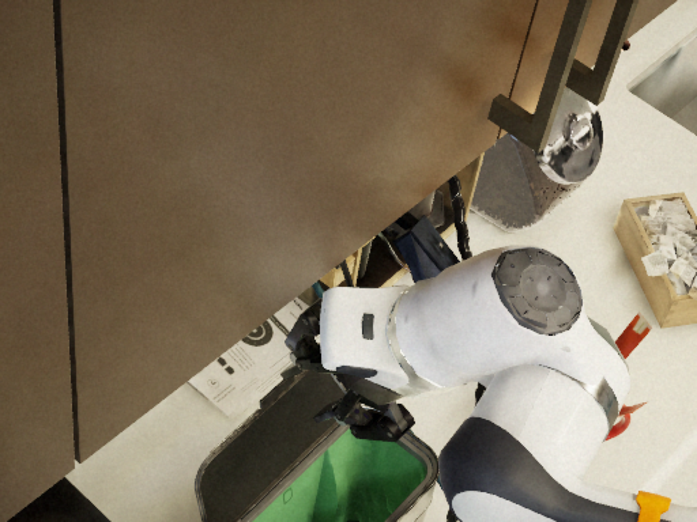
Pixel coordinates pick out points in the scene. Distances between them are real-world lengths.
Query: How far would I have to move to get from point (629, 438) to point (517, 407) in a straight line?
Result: 76cm
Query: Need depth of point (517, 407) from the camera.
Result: 104cm
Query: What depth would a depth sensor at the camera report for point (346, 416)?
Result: 127cm
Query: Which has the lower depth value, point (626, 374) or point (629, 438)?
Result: Point (626, 374)
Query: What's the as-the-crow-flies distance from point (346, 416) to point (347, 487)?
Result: 28cm
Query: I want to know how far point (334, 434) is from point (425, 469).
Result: 10cm
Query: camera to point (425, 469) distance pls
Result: 146cm
